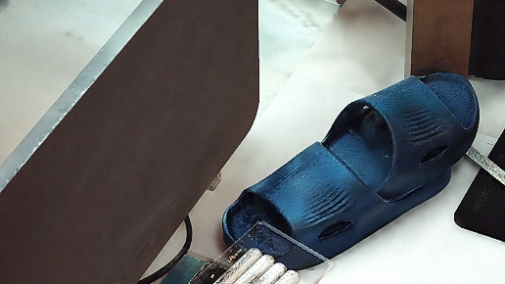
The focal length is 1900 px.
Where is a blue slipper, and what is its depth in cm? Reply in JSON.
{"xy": [438, 134], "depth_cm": 207.9}
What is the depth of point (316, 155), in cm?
206.4
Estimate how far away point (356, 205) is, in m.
2.041
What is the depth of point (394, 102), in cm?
207.3
